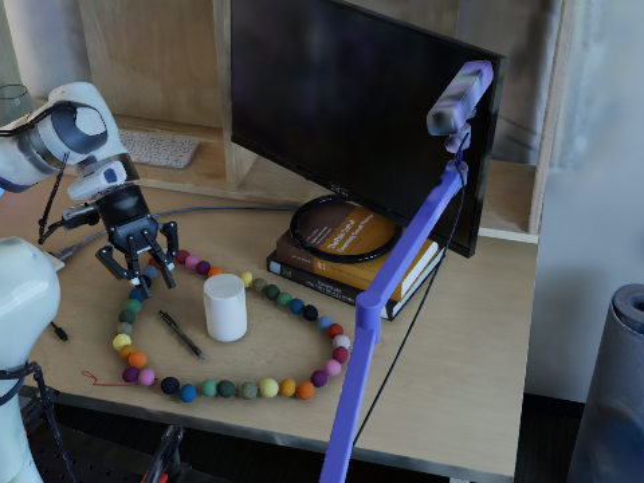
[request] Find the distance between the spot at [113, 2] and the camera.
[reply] Around 1.86m
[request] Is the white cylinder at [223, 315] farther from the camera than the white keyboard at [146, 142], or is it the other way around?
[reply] The white keyboard
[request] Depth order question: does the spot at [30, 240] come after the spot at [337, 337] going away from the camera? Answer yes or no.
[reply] Yes
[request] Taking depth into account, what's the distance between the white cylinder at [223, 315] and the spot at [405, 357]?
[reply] Around 0.30m
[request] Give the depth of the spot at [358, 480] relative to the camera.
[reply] Around 2.15m
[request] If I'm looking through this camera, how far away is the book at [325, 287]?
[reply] Around 1.54m
